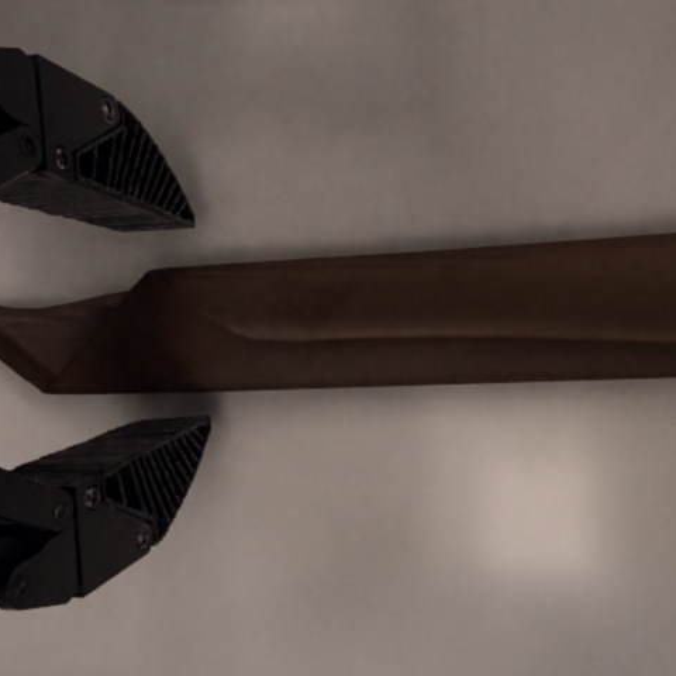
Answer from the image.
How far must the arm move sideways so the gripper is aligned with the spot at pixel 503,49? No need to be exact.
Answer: 11 cm right, roughly.
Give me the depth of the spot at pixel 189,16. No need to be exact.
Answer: Somewhere near 20 cm.
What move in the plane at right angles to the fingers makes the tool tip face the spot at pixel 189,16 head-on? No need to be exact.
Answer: That's 0 cm right and 11 cm up.
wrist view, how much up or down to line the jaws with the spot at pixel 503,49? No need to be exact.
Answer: Approximately 9 cm up.
